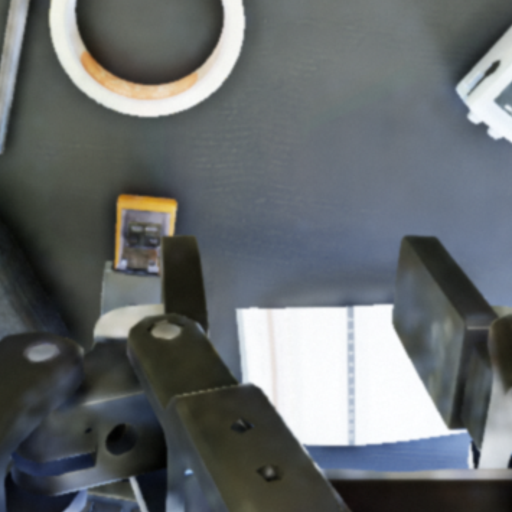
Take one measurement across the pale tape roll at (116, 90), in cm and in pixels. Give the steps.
True size ≈ 9.3 cm
Opposite edges: (50, 16), (243, 16)
Size in pixels = 243 - 50 = 193 px
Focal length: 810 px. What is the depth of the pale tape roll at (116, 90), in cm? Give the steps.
Distance from the camera = focal length * true size / size in pixels = 810 * 9.3 / 193 = 39.0 cm
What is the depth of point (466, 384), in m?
0.14
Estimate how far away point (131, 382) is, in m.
0.12
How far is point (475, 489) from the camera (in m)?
0.10
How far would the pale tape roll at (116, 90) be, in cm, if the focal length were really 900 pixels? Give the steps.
Distance from the camera = focal length * true size / size in pixels = 900 * 9.3 / 193 = 43.4 cm
